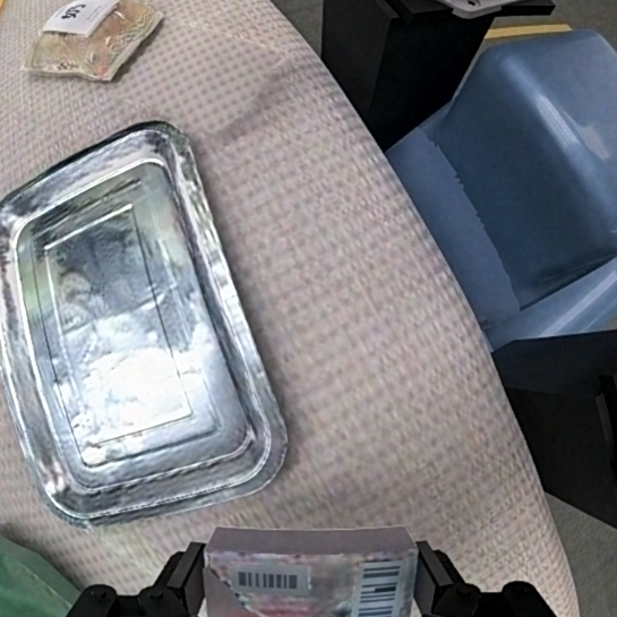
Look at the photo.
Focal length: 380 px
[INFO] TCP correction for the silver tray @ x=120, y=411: Left by 12.1 centimetres, then up by 4.8 centimetres
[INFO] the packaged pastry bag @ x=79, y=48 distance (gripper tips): 38.3 centimetres
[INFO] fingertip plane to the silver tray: 7.6 centimetres
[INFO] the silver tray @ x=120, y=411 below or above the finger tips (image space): Above
